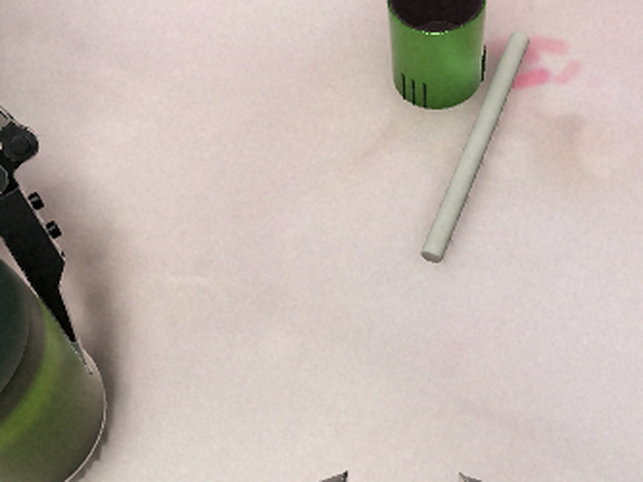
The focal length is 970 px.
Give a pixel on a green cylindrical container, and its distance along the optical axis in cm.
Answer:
(444, 12), 37.1 cm

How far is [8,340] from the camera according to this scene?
0.256m

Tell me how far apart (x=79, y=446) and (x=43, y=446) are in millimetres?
20

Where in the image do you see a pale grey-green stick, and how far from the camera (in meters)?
(467, 173), 0.351 meters

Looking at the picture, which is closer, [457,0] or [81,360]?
[81,360]

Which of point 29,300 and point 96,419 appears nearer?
point 29,300

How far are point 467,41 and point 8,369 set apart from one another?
192mm

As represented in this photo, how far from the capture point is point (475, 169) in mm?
353

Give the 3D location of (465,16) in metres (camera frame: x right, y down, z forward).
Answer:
(0.054, -0.085, 0.365)

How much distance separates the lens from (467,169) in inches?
13.85

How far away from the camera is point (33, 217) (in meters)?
0.282

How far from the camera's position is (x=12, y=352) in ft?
0.844

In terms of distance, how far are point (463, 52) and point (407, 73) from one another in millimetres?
24

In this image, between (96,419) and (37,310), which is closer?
(37,310)

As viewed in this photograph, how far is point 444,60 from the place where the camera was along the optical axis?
34.9 centimetres

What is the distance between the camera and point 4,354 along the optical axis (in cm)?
25.5

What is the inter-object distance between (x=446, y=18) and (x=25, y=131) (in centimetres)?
17.3

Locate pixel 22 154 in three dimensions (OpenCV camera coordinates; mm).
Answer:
(-84, -24, 274)

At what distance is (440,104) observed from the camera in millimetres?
372
